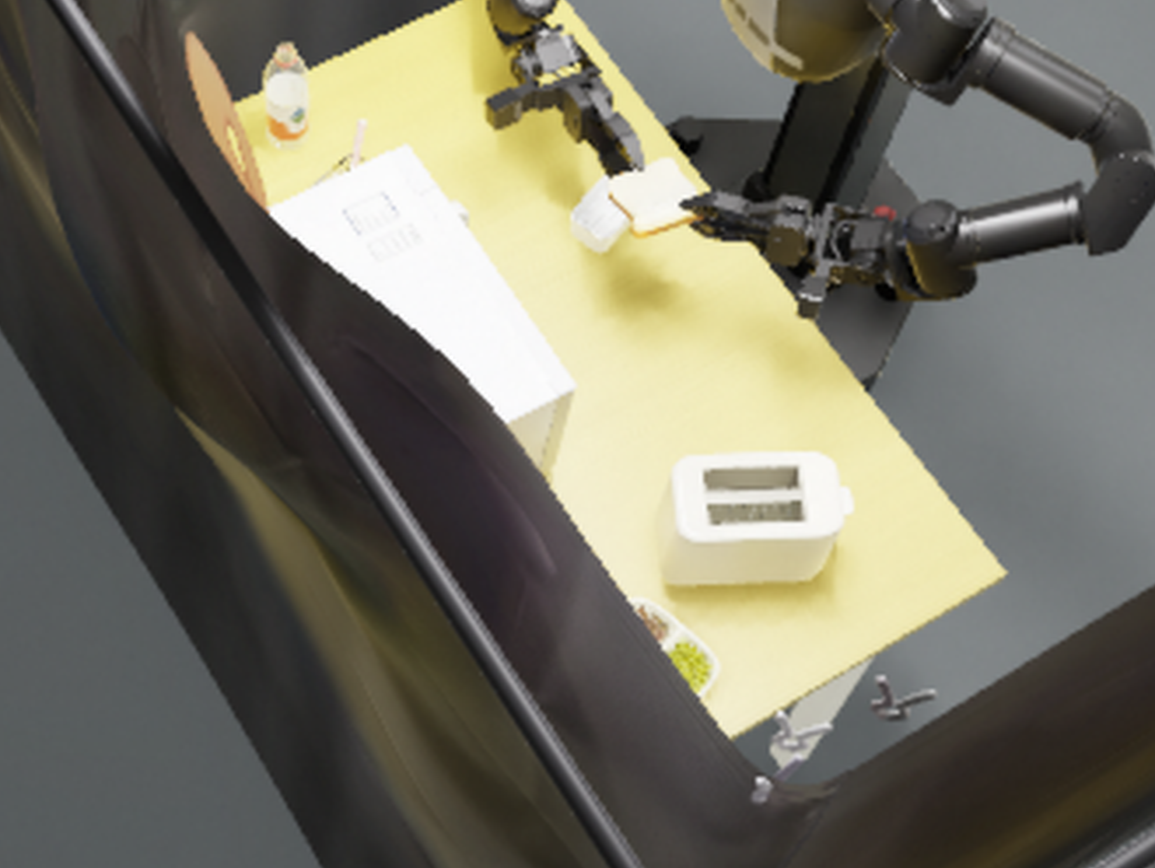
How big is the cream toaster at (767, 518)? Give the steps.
Actual span ≈ 25.1 cm
Edge pixels: (655, 518), (843, 518)
Apparent span = 843 − 655 = 188 px
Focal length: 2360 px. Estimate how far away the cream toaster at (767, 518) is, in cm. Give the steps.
Distance = focal length × actual span ÷ apparent span = 2360 × 25.1 ÷ 188 = 315.1 cm
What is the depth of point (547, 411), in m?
3.061
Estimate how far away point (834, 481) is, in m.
3.108
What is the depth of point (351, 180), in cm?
316.9
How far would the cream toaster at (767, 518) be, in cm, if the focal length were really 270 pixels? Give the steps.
Distance = focal length × actual span ÷ apparent span = 270 × 25.1 ÷ 188 = 36.0 cm
